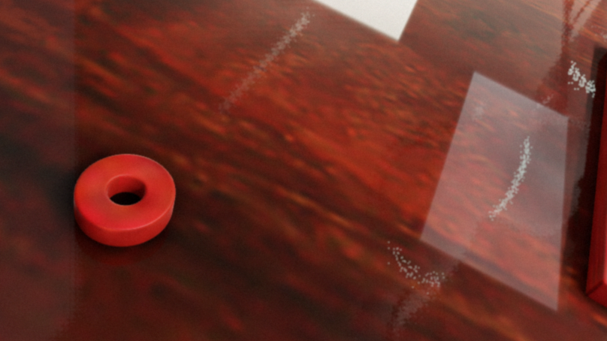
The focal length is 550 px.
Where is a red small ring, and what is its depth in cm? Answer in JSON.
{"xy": [97, 223], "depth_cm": 13.6}
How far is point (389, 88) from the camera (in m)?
0.225
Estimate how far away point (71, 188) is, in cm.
15.0
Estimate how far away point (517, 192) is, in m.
0.202
